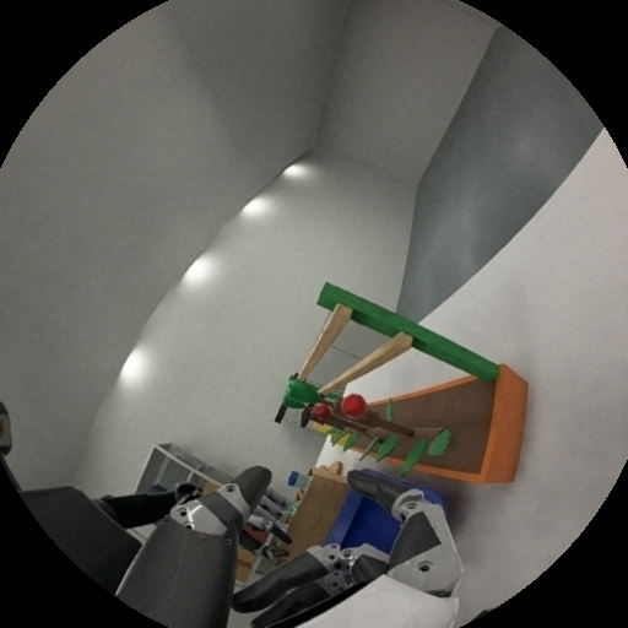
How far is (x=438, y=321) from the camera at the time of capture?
365 millimetres

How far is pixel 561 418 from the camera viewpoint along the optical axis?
90 mm

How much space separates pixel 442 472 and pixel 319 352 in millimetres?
150

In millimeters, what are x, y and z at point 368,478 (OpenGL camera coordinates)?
(24, -71, -84)

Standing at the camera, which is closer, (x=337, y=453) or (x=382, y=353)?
(x=382, y=353)

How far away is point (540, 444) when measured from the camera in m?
0.10

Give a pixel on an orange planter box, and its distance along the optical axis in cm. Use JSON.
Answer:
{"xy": [485, 407], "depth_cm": 13.7}

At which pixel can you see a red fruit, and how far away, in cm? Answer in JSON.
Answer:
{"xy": [350, 406], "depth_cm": 13.7}

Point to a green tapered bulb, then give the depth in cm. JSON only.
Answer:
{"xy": [303, 393], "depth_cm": 16.5}

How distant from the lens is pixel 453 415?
6.74 inches

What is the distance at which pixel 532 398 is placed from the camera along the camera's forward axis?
0.13 m

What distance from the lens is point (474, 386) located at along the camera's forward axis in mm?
162

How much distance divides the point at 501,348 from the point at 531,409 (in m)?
0.08

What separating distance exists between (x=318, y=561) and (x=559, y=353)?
0.690 ft

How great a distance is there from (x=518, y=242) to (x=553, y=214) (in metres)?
0.07

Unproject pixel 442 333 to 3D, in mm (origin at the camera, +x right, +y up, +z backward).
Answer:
(202, -30, -338)

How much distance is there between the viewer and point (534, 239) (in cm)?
17.7

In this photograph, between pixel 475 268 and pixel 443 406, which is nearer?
pixel 443 406

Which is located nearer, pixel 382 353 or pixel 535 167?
pixel 382 353

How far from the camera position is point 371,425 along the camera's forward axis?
164mm
